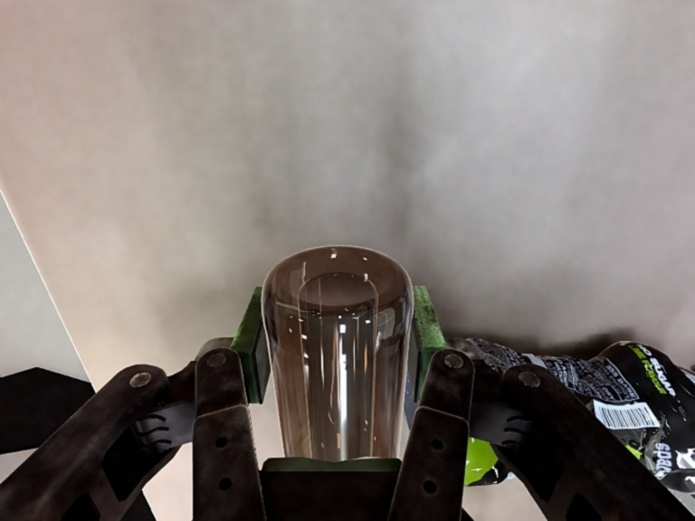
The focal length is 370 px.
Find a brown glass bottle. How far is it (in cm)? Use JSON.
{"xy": [354, 333], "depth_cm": 10.5}
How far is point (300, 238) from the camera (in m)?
0.163
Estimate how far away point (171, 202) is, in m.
0.156
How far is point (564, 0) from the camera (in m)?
0.122
